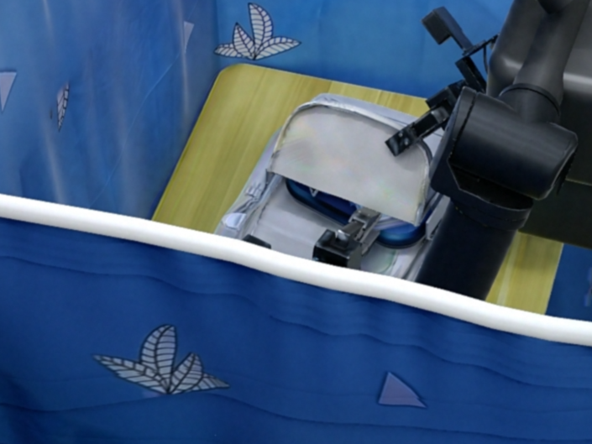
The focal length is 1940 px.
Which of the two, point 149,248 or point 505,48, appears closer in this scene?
point 149,248

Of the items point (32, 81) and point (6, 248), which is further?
point (32, 81)

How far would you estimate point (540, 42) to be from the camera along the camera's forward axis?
2.269 metres

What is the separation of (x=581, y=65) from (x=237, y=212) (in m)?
0.746

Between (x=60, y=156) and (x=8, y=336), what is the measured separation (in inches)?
16.97

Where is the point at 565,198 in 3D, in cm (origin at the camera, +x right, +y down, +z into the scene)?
(33.4, -2.9, 239.7)

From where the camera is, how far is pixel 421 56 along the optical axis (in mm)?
3048

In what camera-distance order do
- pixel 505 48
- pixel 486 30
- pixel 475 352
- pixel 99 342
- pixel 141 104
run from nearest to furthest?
pixel 475 352
pixel 99 342
pixel 505 48
pixel 141 104
pixel 486 30

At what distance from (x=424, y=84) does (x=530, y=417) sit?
124.3 cm

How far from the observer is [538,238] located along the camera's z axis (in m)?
2.867

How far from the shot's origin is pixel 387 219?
2755 mm

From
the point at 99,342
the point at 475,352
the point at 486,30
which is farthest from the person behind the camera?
the point at 486,30

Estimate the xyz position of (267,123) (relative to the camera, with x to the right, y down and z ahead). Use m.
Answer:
(-0.045, -0.154, 3.036)

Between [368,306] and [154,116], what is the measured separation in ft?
3.321

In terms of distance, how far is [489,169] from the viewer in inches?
84.43

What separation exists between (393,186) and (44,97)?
591 millimetres

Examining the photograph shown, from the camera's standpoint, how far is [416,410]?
1.983 metres

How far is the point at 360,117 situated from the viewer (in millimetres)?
2744

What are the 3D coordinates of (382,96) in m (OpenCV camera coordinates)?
(0.137, -0.199, 3.076)

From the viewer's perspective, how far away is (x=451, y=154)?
7.057 ft

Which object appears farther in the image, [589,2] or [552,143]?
[589,2]

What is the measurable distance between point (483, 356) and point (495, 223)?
0.324m

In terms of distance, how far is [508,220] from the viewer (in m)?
2.166
